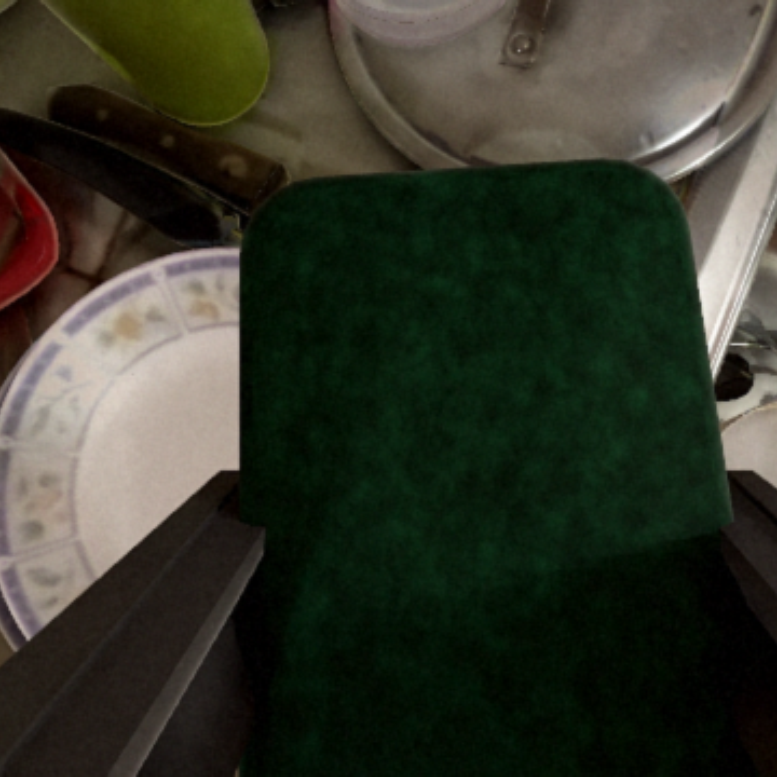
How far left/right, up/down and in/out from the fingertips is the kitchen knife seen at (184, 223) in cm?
left 12.7; up 4.7; forward 14.9
